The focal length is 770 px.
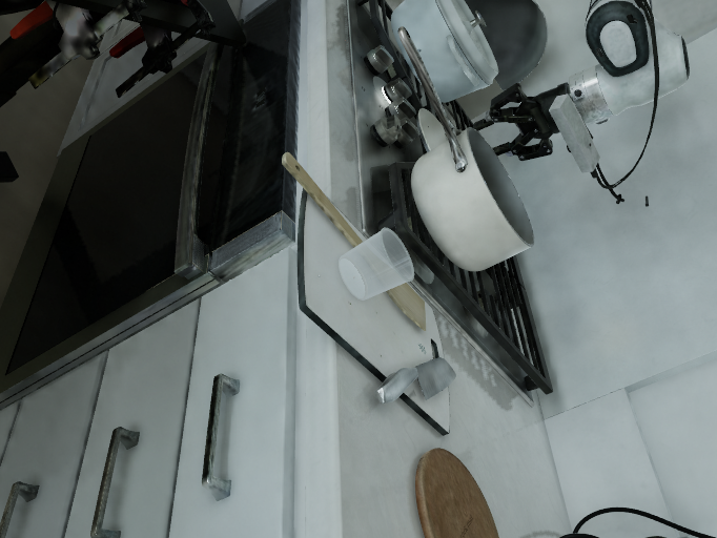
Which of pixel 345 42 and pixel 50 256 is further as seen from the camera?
pixel 50 256

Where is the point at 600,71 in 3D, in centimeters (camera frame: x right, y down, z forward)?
(38.4, -31.3, 121.3)

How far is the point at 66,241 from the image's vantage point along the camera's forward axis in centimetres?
146.5

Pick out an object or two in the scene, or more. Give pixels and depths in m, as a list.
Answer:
- cream pot (473,205): 1.054 m
- hob grate (537,369): 1.295 m
- oven door (70,302): 1.292 m

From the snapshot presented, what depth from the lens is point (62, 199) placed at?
1.623 m

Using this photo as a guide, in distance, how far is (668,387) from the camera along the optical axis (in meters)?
1.277

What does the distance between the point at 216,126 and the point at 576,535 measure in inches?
34.87

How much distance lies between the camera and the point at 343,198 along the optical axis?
102.4 cm

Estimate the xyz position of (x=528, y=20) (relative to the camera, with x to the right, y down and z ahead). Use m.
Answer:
(0.437, -0.639, 1.972)

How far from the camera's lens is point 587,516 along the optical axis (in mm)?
1172

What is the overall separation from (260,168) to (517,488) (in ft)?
1.975

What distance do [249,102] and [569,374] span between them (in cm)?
74.6

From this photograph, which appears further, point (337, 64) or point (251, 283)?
point (337, 64)

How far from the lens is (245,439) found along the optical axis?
0.836 meters

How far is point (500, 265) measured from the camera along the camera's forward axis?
1.436 meters

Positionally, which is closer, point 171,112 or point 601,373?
point 601,373

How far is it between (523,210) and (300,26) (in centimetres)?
59.1

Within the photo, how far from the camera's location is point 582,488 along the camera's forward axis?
123.9 cm
